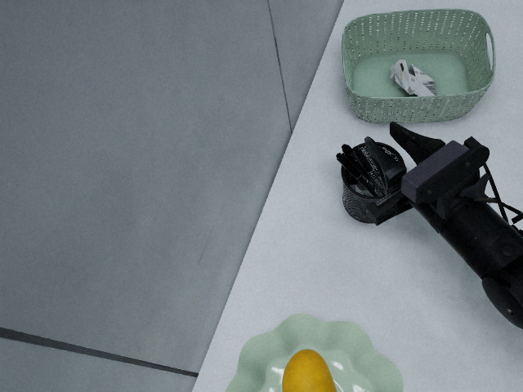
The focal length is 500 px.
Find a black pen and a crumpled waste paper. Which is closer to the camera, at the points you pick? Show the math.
Black pen: at (363, 181), depth ≈ 68.3 cm
Crumpled waste paper: at (400, 69), depth ≈ 79.5 cm
Compare the depths: 68.3 < 79.5
Answer: black pen
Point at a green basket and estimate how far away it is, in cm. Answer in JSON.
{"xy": [368, 94], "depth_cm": 82.0}
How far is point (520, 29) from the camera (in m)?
0.83
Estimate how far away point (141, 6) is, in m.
0.34
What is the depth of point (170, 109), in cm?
41.7
